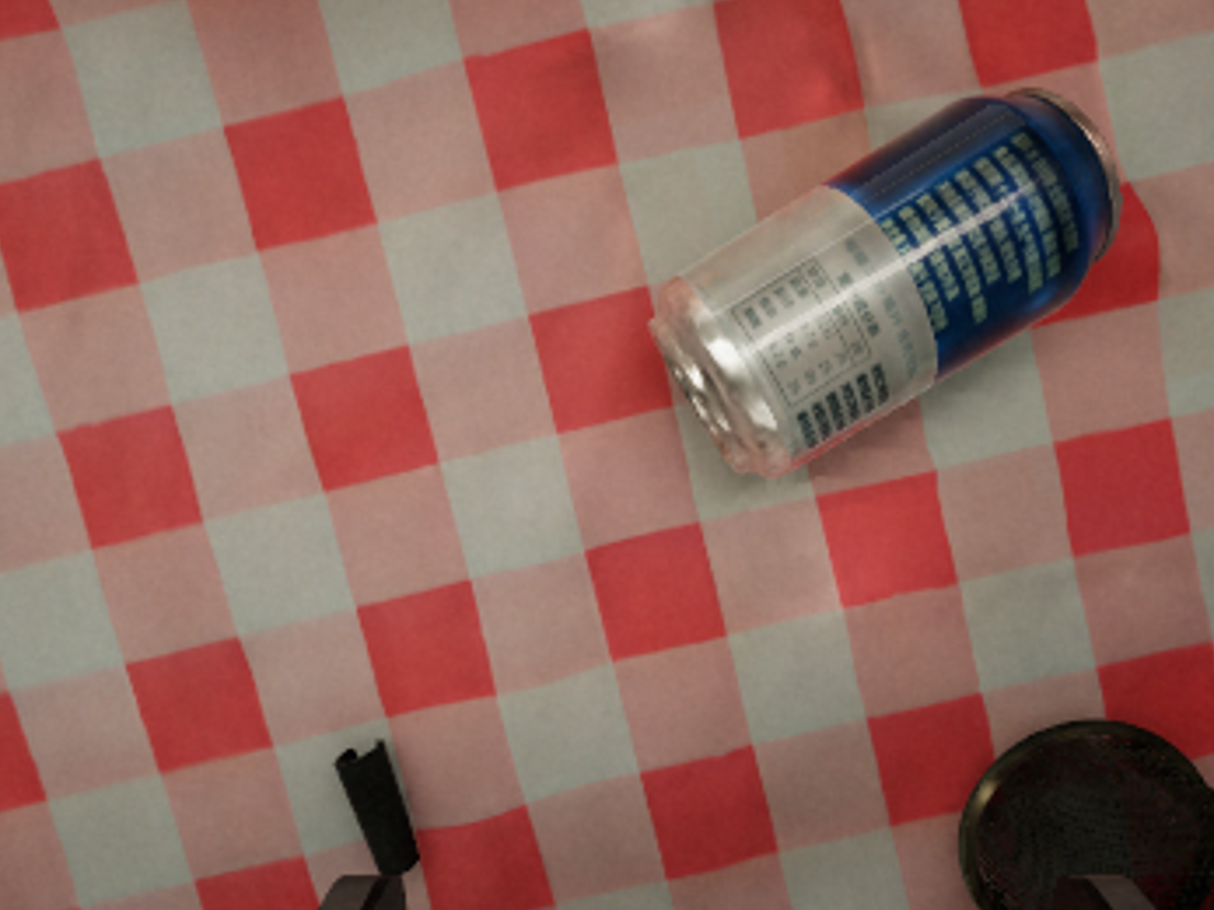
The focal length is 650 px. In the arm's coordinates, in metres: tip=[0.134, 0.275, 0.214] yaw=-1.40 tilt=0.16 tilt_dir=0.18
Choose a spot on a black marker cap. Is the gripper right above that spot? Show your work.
Black marker cap: at (376, 796)
Spot straight below the gripper: (691, 621)
Gap right in the picture ≈ -0.106 m
Gap up in the picture ≈ -0.055 m
Picture right, in the arm's axes = (cos(yaw), sin(yaw)) = (cos(-1.40), sin(-1.40)) = (0.170, -0.985)
Picture up, in the arm's axes = (-sin(yaw), cos(yaw)) = (0.985, 0.170)
Move = gap right * picture right + gap up * picture up = -0.106 * (0.170, -0.985) + (-0.055) * (0.985, 0.170) = (-0.072, 0.095) m
Goal = tip + move = (0.134, 0.275) + (-0.072, 0.095) = (0.062, 0.370) m
Length of the move = sqrt((-0.072)^2 + 0.095^2) = 0.119 m
Lined up (within 0.02 m)? 0.119 >= 0.02, so no
